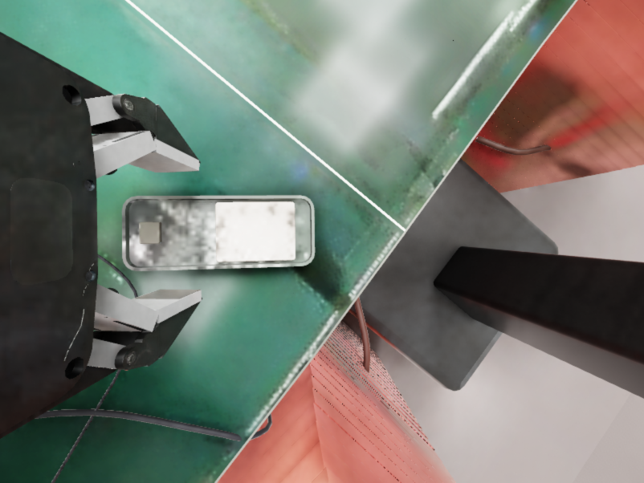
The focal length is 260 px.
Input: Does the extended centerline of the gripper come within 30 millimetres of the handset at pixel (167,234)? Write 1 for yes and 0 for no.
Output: 1
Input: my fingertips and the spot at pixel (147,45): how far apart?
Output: approx. 131 millimetres
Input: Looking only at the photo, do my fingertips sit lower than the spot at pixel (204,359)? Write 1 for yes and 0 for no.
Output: 0
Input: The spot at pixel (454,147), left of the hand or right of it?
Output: right
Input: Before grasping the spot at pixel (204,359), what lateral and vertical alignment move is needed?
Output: 2 millimetres right / 89 millimetres down
